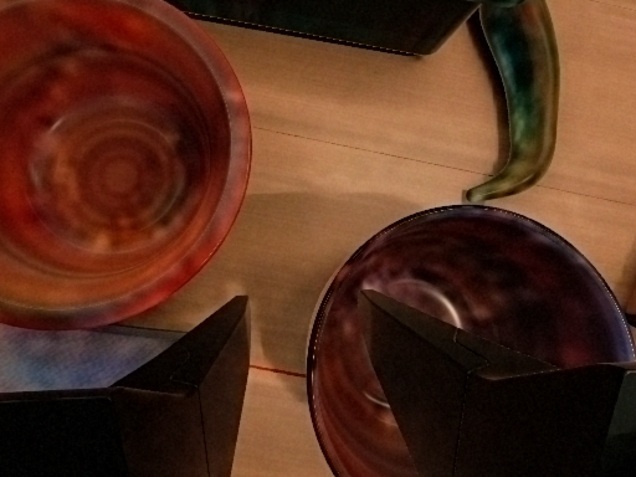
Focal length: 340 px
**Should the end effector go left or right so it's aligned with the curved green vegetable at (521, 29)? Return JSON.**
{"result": "right"}

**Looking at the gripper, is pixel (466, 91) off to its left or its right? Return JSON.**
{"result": "right"}

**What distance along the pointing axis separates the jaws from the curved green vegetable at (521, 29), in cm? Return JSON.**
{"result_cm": 13.8}

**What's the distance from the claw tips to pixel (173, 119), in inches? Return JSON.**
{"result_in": 6.1}

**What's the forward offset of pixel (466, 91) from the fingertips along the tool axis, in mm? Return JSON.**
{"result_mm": 153}

